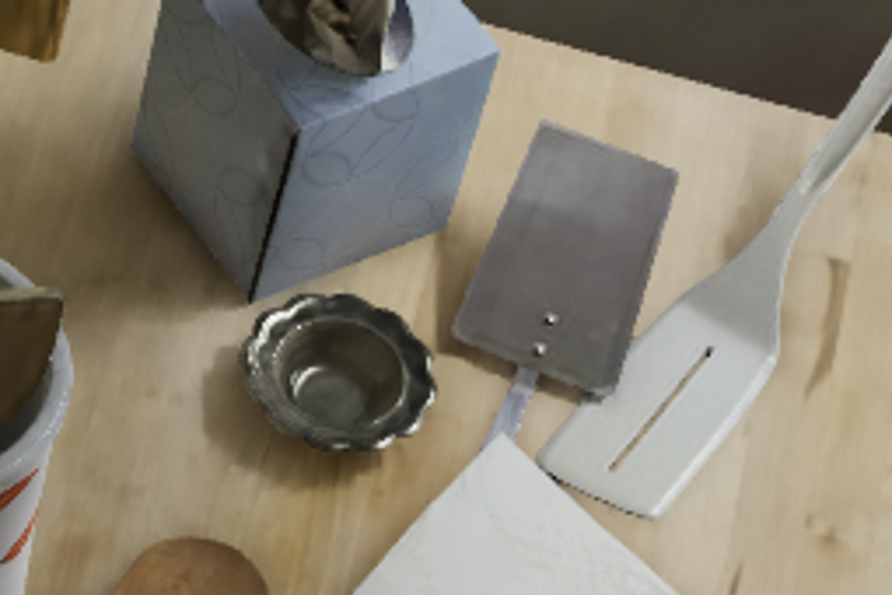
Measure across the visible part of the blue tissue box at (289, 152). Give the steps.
Physical size ≈ 16.4 cm
Edge pixels: (133, 152), (468, 152)
Size in the image = 468 - 133 = 335 px
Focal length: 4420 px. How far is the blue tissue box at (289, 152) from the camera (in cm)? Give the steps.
Distance from the camera = focal length × physical size / size in the image = 4420 × 16.4 / 335 = 216.4 cm
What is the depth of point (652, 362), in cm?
210.8
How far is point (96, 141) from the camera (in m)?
2.14
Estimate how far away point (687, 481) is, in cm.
207.0
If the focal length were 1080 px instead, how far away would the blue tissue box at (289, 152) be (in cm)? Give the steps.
Distance from the camera = focal length × physical size / size in the image = 1080 × 16.4 / 335 = 52.9 cm
